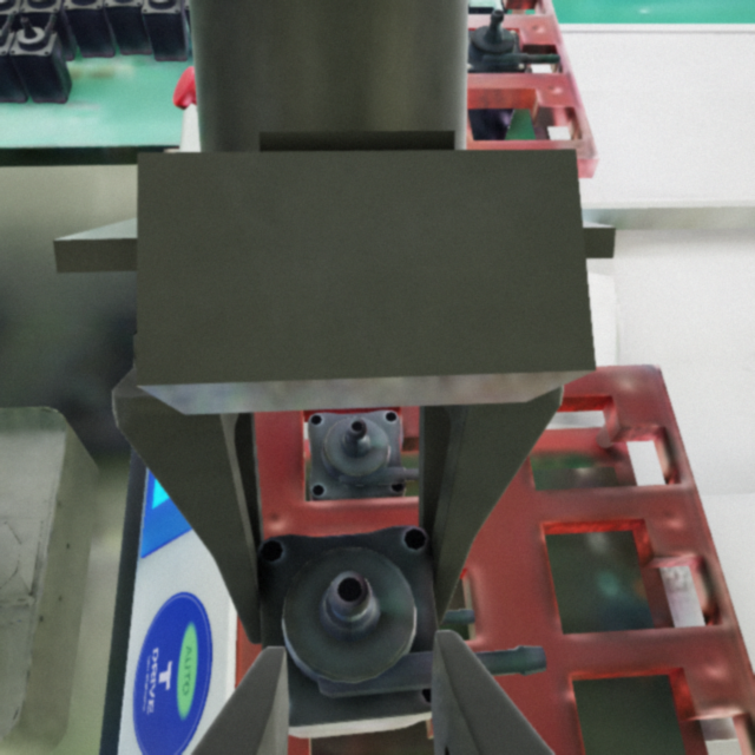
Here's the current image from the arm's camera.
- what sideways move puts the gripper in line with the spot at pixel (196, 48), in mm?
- 30 mm left
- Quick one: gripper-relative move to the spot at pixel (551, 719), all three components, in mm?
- 72 mm right, 148 mm down and 120 mm forward
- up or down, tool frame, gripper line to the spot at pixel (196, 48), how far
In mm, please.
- 83 mm up
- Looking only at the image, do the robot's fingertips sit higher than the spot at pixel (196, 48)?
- no
